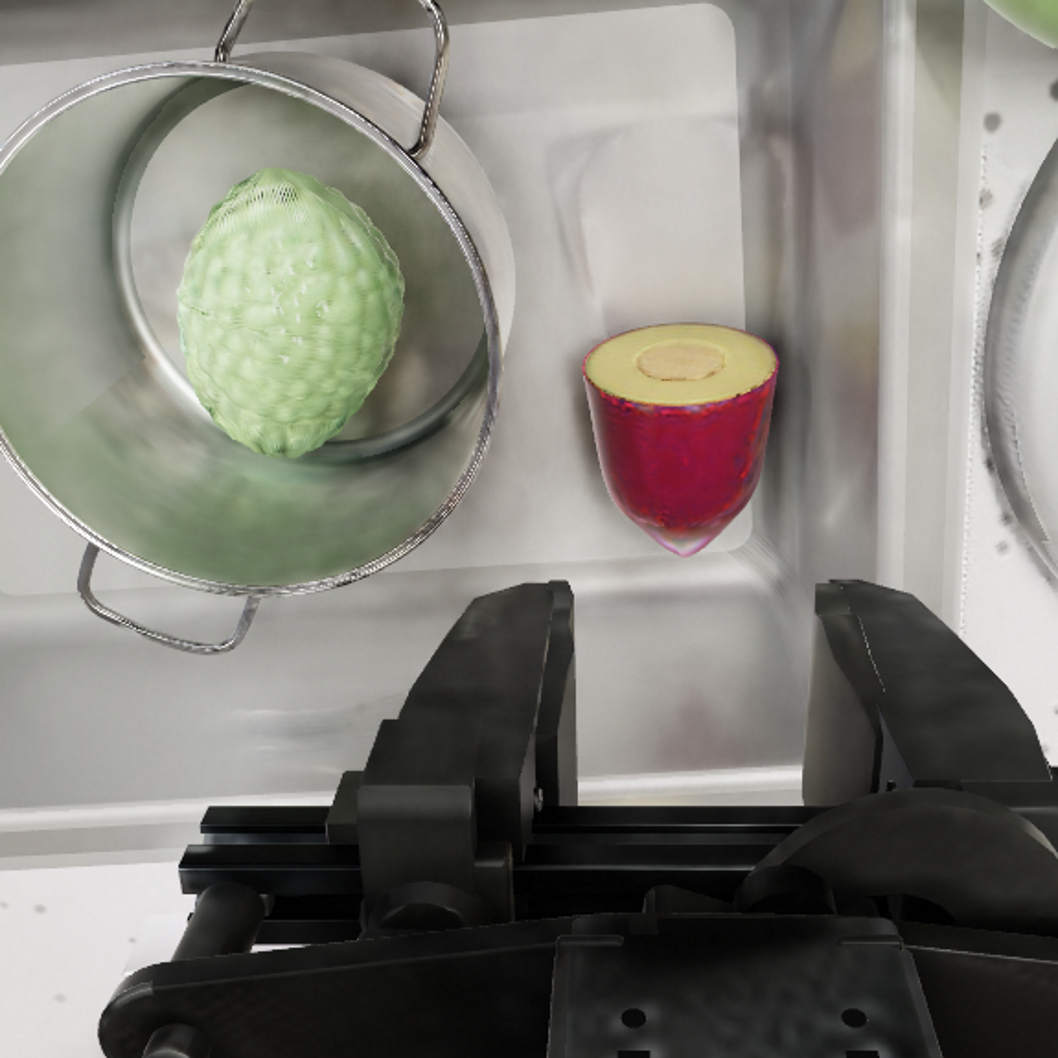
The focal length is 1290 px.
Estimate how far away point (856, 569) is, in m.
0.25
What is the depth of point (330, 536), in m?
0.26
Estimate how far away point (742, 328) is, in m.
0.28
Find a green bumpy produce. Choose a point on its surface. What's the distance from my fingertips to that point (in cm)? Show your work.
Where the fingertips would meet: pixel (686, 664), depth ≈ 16.4 cm
Green bumpy produce: pixel (308, 267), depth ≈ 23.4 cm
Ahead = object depth - fingertip depth = 23.4 - 16.4 = 7.0 cm
Right of the fingertips ≈ -6.6 cm
Down from the fingertips ≈ -6.8 cm
Distance = √(ahead² + right² + down²) = √(7.0² + (-6.6)² + (-6.8)²) = 11.8 cm
